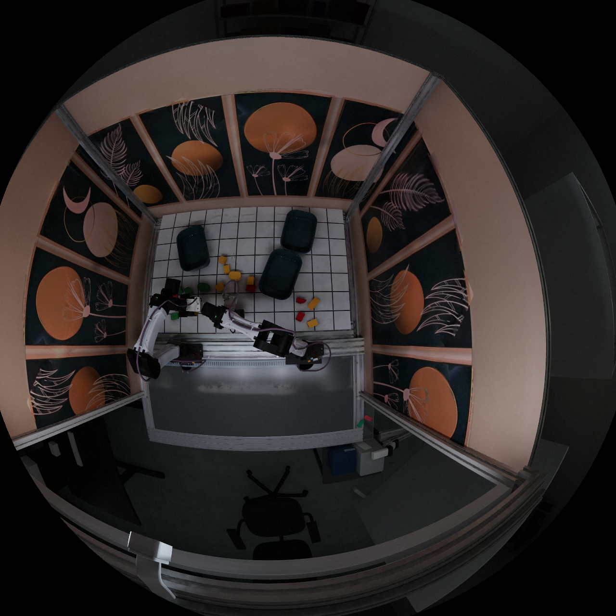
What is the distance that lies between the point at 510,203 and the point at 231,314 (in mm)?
851

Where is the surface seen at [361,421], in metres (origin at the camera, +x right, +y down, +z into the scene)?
(0.291, 0.618, 1.084)

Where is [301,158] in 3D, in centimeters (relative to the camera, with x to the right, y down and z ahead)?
(-2.7, -62.9, 79.4)

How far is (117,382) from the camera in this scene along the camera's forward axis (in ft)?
2.481

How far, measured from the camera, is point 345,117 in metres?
0.572

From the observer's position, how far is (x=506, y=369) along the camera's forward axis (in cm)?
32.3

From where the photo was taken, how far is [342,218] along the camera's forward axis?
47.97 inches

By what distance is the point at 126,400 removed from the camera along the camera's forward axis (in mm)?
765

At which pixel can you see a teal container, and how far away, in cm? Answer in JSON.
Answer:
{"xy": [294, 224], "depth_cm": 116.5}

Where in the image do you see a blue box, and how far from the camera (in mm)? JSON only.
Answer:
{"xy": [342, 460], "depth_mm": 984}

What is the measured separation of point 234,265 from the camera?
43.35 inches

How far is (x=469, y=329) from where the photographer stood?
446 millimetres

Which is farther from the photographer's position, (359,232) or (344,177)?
(359,232)

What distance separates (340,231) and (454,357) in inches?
36.49

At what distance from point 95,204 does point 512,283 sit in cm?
138.9

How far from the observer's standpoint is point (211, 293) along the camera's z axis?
106.8 cm

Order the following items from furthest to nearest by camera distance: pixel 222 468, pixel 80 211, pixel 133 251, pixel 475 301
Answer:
pixel 222 468
pixel 133 251
pixel 80 211
pixel 475 301

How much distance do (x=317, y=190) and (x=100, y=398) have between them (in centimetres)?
143.3

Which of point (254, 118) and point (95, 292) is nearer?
point (254, 118)
